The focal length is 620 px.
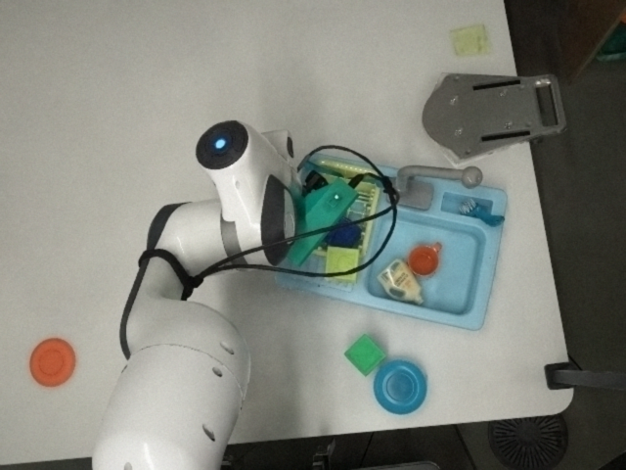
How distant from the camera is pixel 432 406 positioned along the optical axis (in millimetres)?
1183

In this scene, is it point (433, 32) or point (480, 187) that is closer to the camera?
point (480, 187)

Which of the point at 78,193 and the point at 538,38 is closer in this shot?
the point at 78,193

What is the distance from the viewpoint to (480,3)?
4.374 feet

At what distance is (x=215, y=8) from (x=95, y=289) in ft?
2.197

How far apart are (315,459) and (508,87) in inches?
32.03

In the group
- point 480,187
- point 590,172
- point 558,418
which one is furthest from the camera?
point 590,172

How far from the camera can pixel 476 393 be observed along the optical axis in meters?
1.180

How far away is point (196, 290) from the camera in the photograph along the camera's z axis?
4.181 ft

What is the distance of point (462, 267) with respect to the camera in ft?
3.901

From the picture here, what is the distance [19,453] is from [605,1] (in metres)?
1.736

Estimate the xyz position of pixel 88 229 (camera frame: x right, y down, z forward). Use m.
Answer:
(-0.476, -0.011, 1.324)

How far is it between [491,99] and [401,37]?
23.7cm

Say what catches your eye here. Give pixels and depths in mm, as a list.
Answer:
- blue container [391, 380]: 1159 mm
- orange plate [44, 358]: 1270 mm
- green block [366, 353]: 1111 mm
- orange container [421, 263]: 1198 mm
- grey mounting plate [510, 118]: 1256 mm

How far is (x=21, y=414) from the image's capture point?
1.261 metres

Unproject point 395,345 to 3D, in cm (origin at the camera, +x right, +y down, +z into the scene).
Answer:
(16.1, 21.4, 121.3)

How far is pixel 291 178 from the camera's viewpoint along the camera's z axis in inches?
32.89

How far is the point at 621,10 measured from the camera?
5.012 ft
